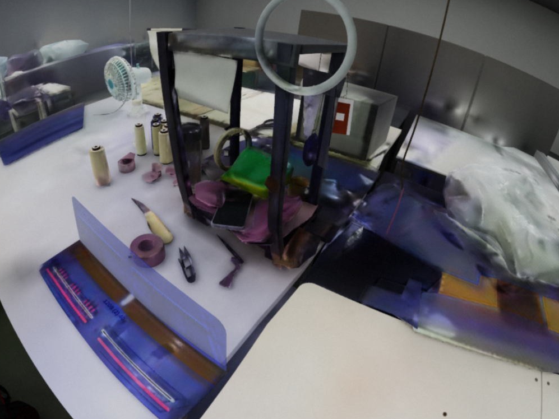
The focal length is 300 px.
**Question:** Estimate the distance that separates the black rack at column 185, row 71 and the point at column 109, row 374.
**Answer:** Measured point to point, the black rack at column 185, row 71 and the point at column 109, row 374 are 55.3 cm apart.

**Question:** Is the black rack at column 185, row 71 less than 30 cm out from the lens? Answer yes or no.
**Answer:** no

**Question:** Estimate how far from the lens the dark blue slab at column 44, row 130 is.
**Answer:** From where the picture was taken, the dark blue slab at column 44, row 130 is about 111.2 cm away.

**Question:** Report the depth value at the point at column 340, row 385.
**Answer:** In camera coordinates, the point at column 340, row 385 has a depth of 45.2 cm.

**Question:** Does the camera see the black phone at column 225, row 217 from a shorter distance than the point at column 419, row 333? Answer yes or no.
**Answer:** no

